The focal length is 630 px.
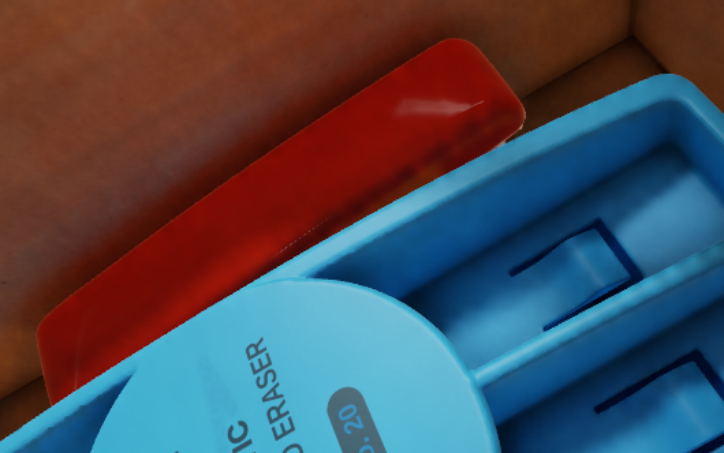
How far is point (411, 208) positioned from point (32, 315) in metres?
0.10

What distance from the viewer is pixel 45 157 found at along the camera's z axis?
4.34 inches

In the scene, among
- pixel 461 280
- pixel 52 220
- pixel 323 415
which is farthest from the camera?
pixel 52 220

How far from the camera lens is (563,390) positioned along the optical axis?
0.08m

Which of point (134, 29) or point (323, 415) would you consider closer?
point (323, 415)

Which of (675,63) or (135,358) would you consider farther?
(675,63)

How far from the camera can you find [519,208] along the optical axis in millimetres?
88

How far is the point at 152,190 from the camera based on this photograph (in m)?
0.12

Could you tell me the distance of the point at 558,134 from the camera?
0.267ft

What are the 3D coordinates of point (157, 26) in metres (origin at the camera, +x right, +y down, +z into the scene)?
(-0.031, -0.030, 0.100)

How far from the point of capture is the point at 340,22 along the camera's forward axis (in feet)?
0.36

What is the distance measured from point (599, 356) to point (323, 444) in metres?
0.04

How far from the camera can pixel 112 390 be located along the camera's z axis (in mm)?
87

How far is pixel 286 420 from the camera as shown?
74 mm

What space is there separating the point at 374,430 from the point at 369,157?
0.165ft

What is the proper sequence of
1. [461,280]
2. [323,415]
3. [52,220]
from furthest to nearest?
[52,220], [461,280], [323,415]

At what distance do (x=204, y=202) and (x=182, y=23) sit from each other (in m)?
0.03

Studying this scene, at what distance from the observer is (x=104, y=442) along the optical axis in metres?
0.08

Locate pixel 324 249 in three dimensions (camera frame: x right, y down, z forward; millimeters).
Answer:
(-5, 3, 83)

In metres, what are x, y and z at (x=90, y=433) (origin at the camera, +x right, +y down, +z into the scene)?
(-0.038, 0.029, 0.093)

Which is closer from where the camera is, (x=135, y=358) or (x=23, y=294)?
(x=135, y=358)

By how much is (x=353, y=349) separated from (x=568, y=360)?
2.6cm
